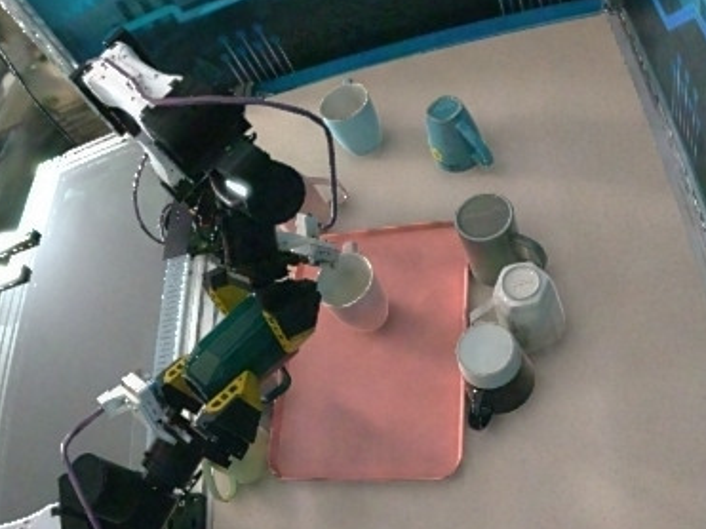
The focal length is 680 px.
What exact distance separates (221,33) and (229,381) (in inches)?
32.04

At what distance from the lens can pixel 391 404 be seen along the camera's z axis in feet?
2.835

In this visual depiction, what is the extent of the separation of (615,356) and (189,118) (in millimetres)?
566

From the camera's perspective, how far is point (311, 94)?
4.126 ft

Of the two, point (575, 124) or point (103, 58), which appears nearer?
point (103, 58)

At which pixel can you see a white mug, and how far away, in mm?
(543, 314), 763 mm

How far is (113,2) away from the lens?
116.6 centimetres

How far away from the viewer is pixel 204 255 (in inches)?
44.77

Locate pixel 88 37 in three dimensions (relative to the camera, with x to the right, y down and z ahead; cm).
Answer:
(-53.1, -45.2, 122.9)

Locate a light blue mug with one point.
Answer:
(353, 101)

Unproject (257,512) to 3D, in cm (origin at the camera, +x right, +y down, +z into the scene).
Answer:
(-13.3, 32.8, 85.6)

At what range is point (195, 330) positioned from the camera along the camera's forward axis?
1060 millimetres

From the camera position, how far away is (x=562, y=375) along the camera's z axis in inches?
31.50

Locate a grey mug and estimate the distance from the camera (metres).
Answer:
(474, 225), 0.828 metres

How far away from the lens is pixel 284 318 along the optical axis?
0.655 metres

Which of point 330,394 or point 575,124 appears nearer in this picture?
point 330,394

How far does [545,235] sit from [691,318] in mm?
238

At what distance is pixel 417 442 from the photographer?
82.3cm

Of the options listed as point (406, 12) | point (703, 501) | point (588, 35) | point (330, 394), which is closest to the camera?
point (703, 501)

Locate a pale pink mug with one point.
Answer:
(354, 284)

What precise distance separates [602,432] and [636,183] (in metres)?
0.374
